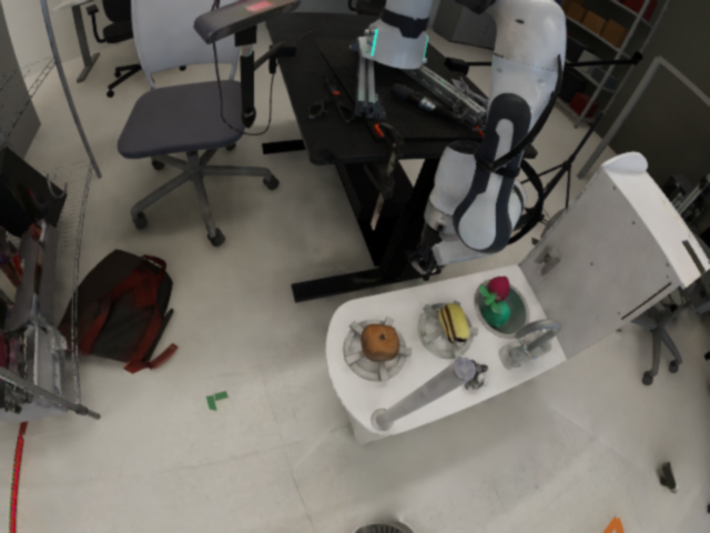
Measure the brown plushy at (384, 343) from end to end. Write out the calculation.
Physical size ~ 7.1 cm
Endpoints: (360, 343), (399, 343)
Size in the image = 399 - 360 = 39 px
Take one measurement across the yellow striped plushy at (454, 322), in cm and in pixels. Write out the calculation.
Physical size ~ 8.5 cm
Endpoints: (445, 305), (464, 341)
Size in the image = sqrt((464 - 445)**2 + (341 - 305)**2) = 41 px
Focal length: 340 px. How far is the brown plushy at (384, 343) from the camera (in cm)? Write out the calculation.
Depth = focal length * physical size / size in the image = 340 * 7.1 / 39 = 61.9 cm
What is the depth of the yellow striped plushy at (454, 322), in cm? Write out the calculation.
Depth = focal length * physical size / size in the image = 340 * 8.5 / 41 = 70.5 cm
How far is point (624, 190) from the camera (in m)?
0.536
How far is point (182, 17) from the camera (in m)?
0.945
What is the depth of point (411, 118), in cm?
71.1
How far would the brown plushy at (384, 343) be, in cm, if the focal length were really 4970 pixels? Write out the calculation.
Depth = focal length * physical size / size in the image = 4970 * 7.1 / 39 = 904.8 cm
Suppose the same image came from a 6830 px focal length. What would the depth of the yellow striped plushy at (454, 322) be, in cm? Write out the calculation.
Depth = focal length * physical size / size in the image = 6830 * 8.5 / 41 = 1416.0 cm
